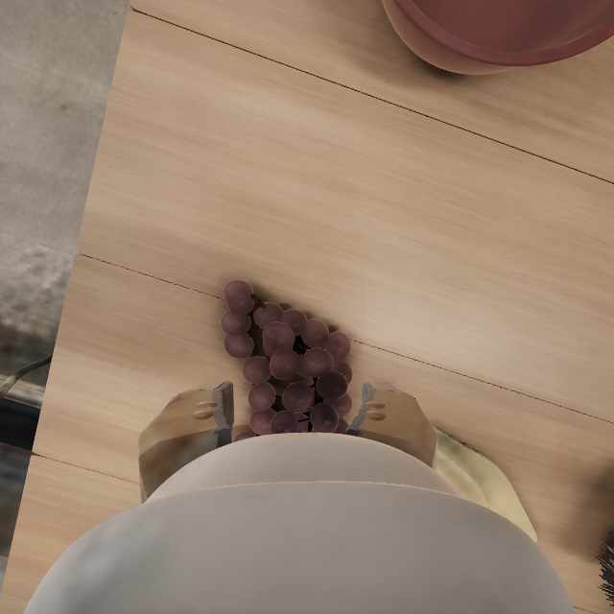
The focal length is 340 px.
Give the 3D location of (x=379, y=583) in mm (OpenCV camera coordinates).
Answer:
(9, 34, 42)

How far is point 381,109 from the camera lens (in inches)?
8.18

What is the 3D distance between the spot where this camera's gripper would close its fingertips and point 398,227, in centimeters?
12.1

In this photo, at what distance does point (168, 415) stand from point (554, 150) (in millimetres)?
259

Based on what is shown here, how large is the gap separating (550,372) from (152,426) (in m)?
0.249

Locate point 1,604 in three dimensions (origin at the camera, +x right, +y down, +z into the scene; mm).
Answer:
(-234, 228, 262)

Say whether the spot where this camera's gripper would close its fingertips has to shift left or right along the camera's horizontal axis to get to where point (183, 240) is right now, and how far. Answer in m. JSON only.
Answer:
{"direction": "left", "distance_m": 0.074}

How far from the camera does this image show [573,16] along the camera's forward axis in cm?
17.7

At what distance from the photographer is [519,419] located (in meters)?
0.238

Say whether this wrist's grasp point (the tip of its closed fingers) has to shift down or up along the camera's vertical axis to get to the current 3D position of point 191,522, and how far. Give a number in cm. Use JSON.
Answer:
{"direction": "up", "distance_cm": 1.8}

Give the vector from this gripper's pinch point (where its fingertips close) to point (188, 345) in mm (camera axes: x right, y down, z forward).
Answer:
(-74, -23, 37)

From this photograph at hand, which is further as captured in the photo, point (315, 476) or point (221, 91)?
point (221, 91)

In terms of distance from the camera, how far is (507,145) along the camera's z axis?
0.694ft

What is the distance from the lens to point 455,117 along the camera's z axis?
0.208 metres

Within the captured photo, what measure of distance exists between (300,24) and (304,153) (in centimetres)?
7.1

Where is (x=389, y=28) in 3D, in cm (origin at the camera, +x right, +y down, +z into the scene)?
(4.8, -16.4, 20.1)

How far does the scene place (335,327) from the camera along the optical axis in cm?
22.9

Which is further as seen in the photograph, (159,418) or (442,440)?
(442,440)

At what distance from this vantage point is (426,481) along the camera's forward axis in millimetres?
69

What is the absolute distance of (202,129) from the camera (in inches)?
8.26

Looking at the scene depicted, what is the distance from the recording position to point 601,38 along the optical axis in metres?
0.146

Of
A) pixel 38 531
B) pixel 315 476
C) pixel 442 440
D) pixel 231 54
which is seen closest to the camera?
pixel 315 476

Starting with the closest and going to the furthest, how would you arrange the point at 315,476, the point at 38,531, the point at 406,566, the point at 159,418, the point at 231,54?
the point at 406,566 → the point at 315,476 → the point at 159,418 → the point at 231,54 → the point at 38,531

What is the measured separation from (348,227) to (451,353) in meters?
0.109

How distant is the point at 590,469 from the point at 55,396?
380 millimetres

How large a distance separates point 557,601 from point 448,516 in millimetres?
17

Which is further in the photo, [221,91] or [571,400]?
[571,400]
